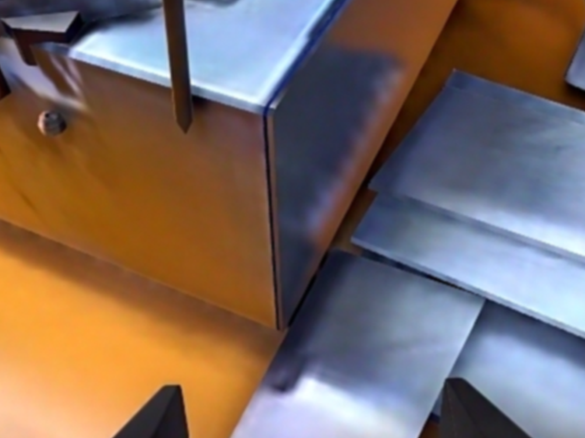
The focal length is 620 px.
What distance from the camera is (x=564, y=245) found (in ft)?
0.510

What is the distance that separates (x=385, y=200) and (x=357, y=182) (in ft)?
0.038

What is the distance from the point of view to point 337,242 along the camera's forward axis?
0.181 m

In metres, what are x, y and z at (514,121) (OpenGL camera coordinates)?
(0.070, 0.031, -0.197)

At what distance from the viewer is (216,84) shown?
0.335 ft

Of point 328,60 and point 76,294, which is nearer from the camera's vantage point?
point 328,60

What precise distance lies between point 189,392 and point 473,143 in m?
0.109

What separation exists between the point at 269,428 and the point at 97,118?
0.077 m

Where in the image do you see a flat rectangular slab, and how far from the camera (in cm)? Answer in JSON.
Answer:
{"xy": [315, 406], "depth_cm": 14.2}

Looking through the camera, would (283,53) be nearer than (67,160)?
Yes

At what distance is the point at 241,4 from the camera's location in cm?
11.7

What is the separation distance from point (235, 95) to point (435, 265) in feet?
0.248

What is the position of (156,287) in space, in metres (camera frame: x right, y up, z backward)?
(-0.038, -0.019, -0.171)

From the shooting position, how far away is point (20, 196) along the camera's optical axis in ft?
0.525

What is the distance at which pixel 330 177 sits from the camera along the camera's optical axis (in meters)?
0.146

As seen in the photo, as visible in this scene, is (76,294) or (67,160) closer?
(67,160)

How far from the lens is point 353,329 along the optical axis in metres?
0.151

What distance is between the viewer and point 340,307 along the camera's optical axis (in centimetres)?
15.4
